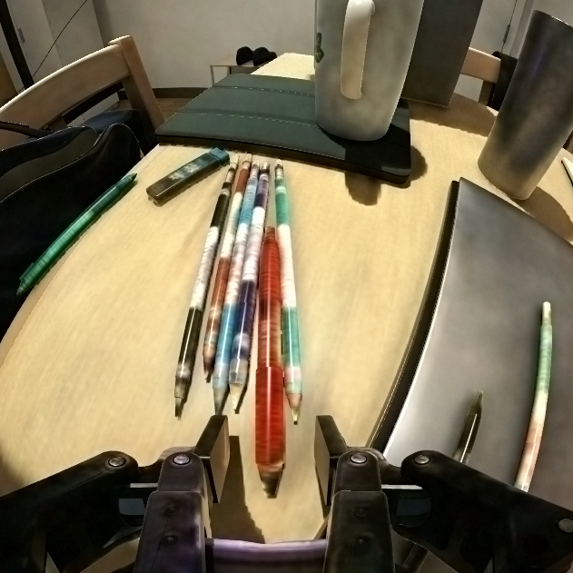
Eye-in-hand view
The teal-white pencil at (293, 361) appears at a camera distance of 145 mm.
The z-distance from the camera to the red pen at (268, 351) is 143 mm.
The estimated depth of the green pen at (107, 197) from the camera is 210 mm.
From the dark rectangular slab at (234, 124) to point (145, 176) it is 99 mm.
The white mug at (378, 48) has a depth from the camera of 167 mm.
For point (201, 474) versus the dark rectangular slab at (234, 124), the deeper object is the dark rectangular slab at (234, 124).
